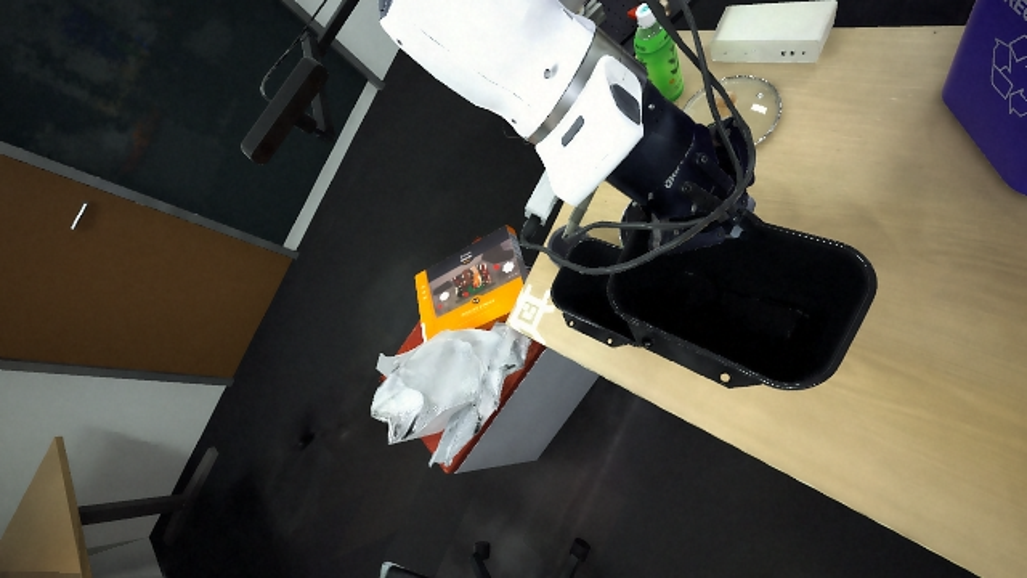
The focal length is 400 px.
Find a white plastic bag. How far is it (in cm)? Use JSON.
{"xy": [453, 360], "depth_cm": 89.9}
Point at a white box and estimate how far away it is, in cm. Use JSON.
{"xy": [750, 36], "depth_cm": 72.2}
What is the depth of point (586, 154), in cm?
24.1
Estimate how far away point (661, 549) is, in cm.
124.9
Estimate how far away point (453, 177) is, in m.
2.20
